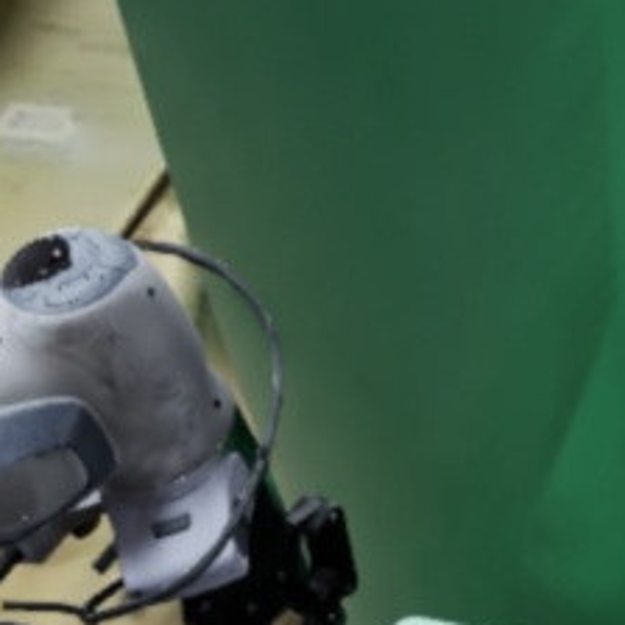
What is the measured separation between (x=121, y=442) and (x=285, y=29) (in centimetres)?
61.7

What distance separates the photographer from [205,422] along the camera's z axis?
8.529 ft

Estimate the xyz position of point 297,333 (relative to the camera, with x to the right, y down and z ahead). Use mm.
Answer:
(-10, 14, 3344)

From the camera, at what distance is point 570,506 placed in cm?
301.2

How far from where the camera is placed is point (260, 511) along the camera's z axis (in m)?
2.65

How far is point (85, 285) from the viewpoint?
2.54 m

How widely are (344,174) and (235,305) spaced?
338 mm

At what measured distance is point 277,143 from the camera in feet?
10.60

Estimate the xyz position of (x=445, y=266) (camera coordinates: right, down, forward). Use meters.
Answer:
(0.082, -0.028, 3.064)

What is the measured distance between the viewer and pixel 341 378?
3.29 metres

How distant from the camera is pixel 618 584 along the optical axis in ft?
9.80

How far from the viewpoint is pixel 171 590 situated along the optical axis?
2572 mm

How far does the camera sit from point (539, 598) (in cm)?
308.6

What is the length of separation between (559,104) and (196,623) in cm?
39.5

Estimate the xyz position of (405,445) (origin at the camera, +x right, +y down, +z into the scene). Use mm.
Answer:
(61, 86, 3215)
